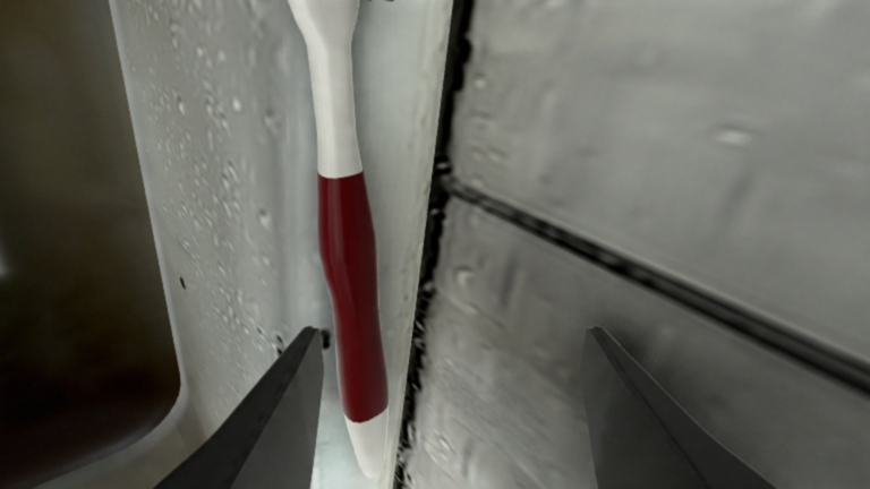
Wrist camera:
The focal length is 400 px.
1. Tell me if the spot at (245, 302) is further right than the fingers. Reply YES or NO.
NO
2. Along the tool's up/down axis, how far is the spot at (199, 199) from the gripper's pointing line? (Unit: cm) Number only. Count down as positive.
-1.2
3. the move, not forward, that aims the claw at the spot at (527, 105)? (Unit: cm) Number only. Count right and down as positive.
[+1.7, -4.7]
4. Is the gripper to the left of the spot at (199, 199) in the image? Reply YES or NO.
NO
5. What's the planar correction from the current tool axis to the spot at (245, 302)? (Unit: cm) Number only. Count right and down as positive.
[-6.6, +1.5]
